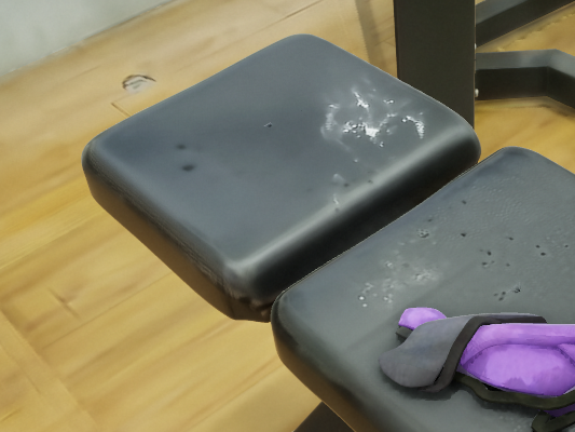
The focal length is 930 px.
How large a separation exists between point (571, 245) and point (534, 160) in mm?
85

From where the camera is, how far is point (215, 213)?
0.631 metres

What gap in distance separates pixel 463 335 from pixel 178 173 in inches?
10.23

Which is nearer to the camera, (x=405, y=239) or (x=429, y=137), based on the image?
(x=405, y=239)

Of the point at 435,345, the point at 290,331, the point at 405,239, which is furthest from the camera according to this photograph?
the point at 405,239

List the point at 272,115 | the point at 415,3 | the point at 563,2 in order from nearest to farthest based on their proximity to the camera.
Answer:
the point at 272,115 → the point at 415,3 → the point at 563,2

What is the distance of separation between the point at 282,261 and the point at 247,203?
5.5 cm

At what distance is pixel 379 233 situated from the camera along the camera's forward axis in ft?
1.967

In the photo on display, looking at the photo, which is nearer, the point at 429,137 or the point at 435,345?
the point at 435,345

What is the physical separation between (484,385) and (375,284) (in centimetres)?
9.5

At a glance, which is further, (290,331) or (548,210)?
(548,210)

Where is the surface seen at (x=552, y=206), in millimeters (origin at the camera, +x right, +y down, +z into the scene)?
(173, -6, 604)

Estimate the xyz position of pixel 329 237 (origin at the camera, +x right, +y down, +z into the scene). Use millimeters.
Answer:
(28, 14, 619)

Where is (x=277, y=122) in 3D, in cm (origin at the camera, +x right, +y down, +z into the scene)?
(-0.7, -7.0, 69.8)

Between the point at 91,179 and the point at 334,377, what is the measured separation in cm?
27.7

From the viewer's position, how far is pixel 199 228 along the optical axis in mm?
622

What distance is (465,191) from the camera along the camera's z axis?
2.036ft

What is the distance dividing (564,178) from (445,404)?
0.205 m

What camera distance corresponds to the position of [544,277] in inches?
21.97

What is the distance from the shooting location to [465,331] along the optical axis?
1.639 ft

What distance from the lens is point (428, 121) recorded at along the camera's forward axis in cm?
68.3

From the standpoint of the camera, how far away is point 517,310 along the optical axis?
0.540m

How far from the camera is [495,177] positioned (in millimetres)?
627
